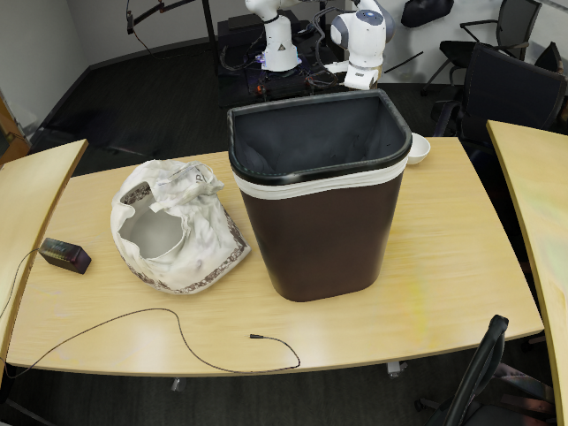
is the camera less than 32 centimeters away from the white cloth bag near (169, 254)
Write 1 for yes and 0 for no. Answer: 0
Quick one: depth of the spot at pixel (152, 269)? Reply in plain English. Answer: Estimated at 74.3 centimeters.
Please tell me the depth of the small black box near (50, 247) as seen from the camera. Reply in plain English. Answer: That's 93.6 centimeters.
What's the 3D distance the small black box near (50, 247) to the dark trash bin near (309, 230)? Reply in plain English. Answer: About 85.2 centimeters apart.
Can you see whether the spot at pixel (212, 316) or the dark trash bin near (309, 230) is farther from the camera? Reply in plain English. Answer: Looks like the spot at pixel (212, 316).
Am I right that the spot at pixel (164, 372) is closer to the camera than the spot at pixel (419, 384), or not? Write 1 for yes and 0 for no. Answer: 1
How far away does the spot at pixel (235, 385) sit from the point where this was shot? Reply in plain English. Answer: Roughly 137.8 centimeters from the viewpoint.
